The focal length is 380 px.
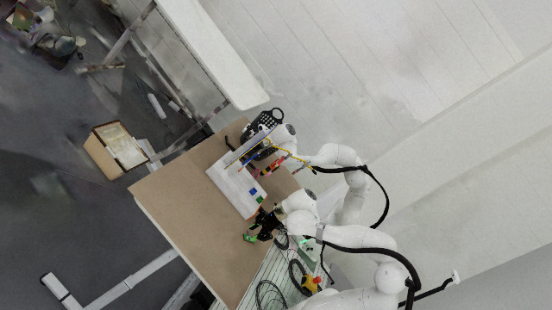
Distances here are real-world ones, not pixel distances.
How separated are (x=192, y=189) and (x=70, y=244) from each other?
35.99 inches

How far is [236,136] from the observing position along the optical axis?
2.21 m

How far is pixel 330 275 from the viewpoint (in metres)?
2.46

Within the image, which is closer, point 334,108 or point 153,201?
point 153,201

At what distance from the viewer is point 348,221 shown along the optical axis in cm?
214.4

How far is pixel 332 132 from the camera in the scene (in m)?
3.43

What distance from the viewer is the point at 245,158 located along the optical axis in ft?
7.03

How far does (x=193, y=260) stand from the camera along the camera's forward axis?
1.41 meters

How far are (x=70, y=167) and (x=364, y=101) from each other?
2.28m

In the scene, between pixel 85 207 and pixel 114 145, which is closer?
pixel 85 207

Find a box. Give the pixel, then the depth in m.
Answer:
(113, 154), 2.394 m

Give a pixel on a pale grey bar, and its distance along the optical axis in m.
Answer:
(160, 114), 3.271 m

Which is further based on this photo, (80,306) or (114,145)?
(114,145)

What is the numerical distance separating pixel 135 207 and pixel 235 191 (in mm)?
1075

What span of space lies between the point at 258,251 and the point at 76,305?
3.100 ft

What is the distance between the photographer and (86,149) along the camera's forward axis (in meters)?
2.47

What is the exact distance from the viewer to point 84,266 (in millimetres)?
2035

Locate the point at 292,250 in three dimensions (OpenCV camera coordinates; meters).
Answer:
(0.100, 0.567, 2.271)

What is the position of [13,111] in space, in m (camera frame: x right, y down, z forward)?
(-1.535, -0.255, 2.229)
